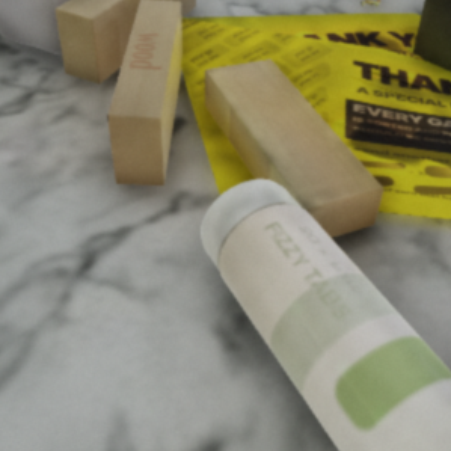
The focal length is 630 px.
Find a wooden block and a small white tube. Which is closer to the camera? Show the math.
Wooden block: at (285, 157), depth ≈ 18.4 cm
Small white tube: at (374, 368), depth ≈ 11.9 cm
Compare the depths: 11.9 < 18.4
Closer: small white tube
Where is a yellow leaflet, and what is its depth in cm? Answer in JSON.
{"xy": [368, 32], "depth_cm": 27.4}
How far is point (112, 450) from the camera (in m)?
0.134
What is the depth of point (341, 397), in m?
0.119
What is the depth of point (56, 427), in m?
0.136
